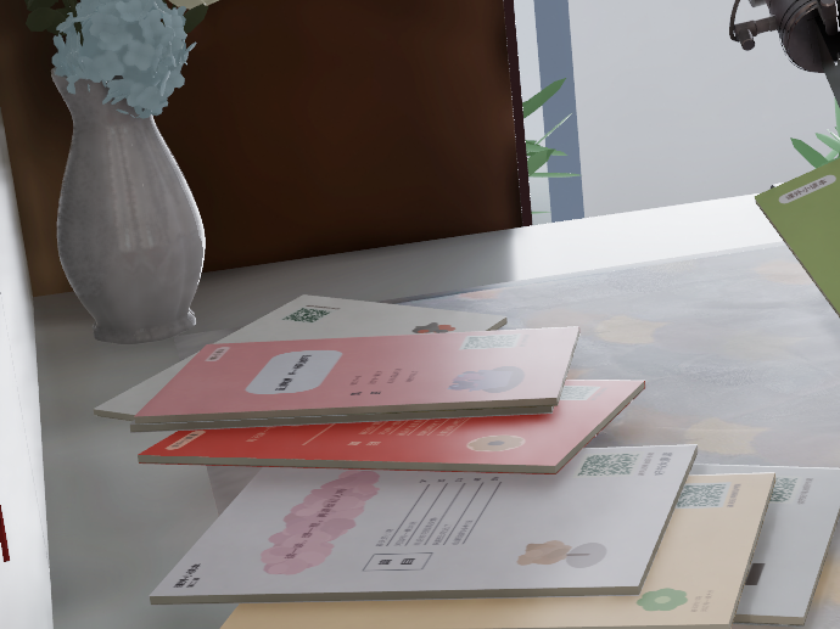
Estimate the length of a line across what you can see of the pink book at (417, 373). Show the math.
Physical size ≈ 23.9 cm
Edge pixels: (165, 385), (569, 366)
Apparent size = √((569 - 165)² + (385 - 366)²) = 404 px
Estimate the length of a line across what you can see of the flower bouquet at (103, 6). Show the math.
Physical size ≈ 12.5 cm
Edge pixels: (26, 6), (208, 6)
Apparent size = 208 - 26 = 182 px
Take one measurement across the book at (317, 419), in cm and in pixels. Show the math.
Physical size ≈ 23.8 cm
Edge pixels: (130, 426), (552, 412)
Apparent size = √((552 - 130)² + (426 - 412)²) = 422 px
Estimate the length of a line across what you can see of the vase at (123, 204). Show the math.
Physical size ≈ 8.7 cm
Edge pixels: (58, 207), (195, 202)
Apparent size = √((195 - 58)² + (207 - 202)²) = 137 px
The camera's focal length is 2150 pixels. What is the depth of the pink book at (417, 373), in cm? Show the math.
Distance = focal length · physical size / apparent size = 2150 · 23.9 / 404 = 127.2 cm
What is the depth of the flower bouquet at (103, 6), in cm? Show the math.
Distance = focal length · physical size / apparent size = 2150 · 12.5 / 182 = 147.7 cm
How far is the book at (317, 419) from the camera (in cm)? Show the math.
Distance = focal length · physical size / apparent size = 2150 · 23.8 / 422 = 121.3 cm
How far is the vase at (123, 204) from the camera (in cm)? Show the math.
Distance = focal length · physical size / apparent size = 2150 · 8.7 / 137 = 136.5 cm
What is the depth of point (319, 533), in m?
1.068
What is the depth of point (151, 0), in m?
1.349
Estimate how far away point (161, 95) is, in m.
1.363
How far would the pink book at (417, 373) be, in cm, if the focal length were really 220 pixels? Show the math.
Distance = focal length · physical size / apparent size = 220 · 23.9 / 404 = 13.0 cm
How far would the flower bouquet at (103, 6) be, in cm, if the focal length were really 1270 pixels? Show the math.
Distance = focal length · physical size / apparent size = 1270 · 12.5 / 182 = 87.2 cm
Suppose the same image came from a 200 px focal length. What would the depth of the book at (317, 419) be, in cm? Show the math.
Distance = focal length · physical size / apparent size = 200 · 23.8 / 422 = 11.3 cm
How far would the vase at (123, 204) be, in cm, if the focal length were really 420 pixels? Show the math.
Distance = focal length · physical size / apparent size = 420 · 8.7 / 137 = 26.7 cm
